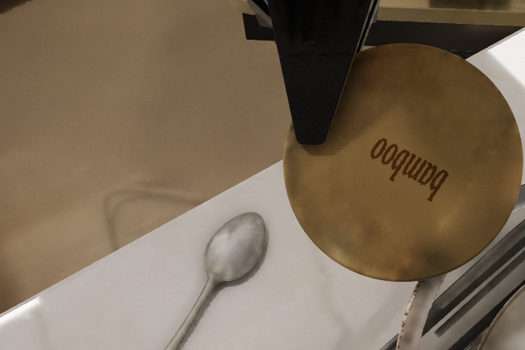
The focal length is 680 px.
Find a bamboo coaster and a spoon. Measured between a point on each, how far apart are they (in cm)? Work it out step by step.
Bamboo coaster: at (438, 146), depth ≈ 26.6 cm
Spoon: at (227, 241), depth ≈ 46.5 cm
Offset in the image plane ≈ 11.0 cm
Depth offset = 46.5 - 26.6 = 19.9 cm
Straight-line distance = √(offset in the image plane² + depth offset²) = √(11.0² + 19.9²) = 22.7 cm
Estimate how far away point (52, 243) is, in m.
1.55
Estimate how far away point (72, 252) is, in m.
1.54
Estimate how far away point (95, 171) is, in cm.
164.0
